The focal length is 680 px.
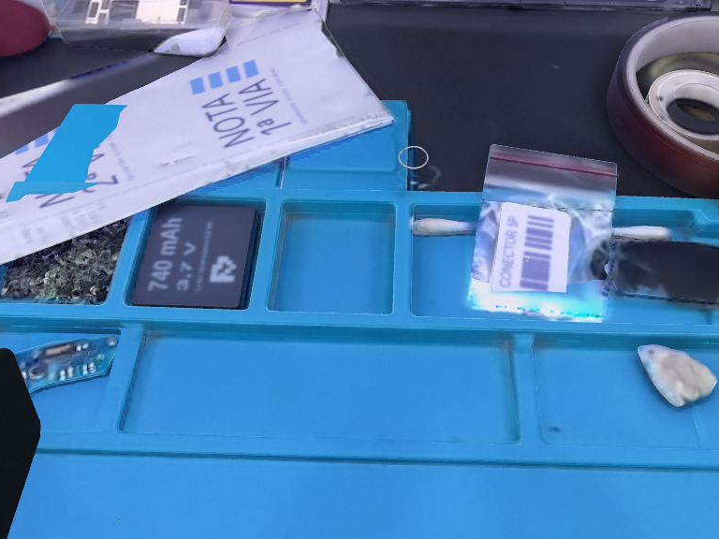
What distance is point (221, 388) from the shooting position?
19.3cm

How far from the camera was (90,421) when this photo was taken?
0.189 metres

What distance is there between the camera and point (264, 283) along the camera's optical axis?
201 millimetres

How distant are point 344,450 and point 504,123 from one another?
14.0cm

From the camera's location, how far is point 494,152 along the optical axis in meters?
0.218

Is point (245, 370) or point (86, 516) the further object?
point (245, 370)

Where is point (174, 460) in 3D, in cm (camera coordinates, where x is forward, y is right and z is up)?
(18.1, -4.8, -5.0)

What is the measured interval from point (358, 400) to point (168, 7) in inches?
7.37

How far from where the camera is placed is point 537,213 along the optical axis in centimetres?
21.2

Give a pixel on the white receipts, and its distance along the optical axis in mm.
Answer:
(215, 123), 243 mm

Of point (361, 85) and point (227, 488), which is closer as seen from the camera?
point (227, 488)

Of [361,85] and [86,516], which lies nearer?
[86,516]

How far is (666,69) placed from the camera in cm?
26.9

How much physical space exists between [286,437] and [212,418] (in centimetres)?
2.2

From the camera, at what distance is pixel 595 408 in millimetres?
185

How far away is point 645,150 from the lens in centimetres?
23.4

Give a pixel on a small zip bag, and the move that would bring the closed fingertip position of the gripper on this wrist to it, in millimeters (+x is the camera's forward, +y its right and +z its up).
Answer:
(522,235), offset (127, 48, 24)

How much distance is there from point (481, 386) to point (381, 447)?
0.111ft

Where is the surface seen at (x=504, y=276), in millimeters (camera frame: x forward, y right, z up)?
(209, 45, -2)
